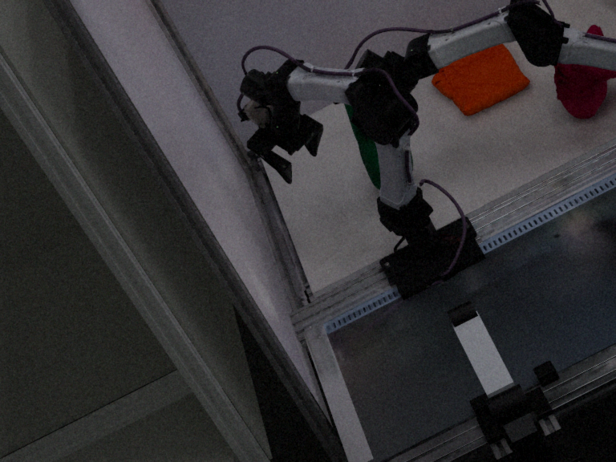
Can you tell how far pixel 269,237 is from the camera? Use a full sentence. Answer: Pixel 269,237 is at a depth of 3.29 m.
Which sits in front relative to the camera, pixel 366,197 or pixel 447,435? Use a full sentence. Answer: Weighing pixel 366,197 against pixel 447,435 for camera distance, the nearer is pixel 447,435.
What's the depth of pixel 322,14 in this frame? Use a full sentence. Answer: The range from the camera to pixel 322,14 is 3.45 m.
In terms of distance to the camera, which is greater: pixel 218,89 or pixel 273,153? Use a full sentence. Answer: Looking at pixel 218,89 and pixel 273,153, the one further back is pixel 218,89.
Say whether pixel 565,137 is located less than 1 m from the camera that shot this. (Y/N) Answer: N
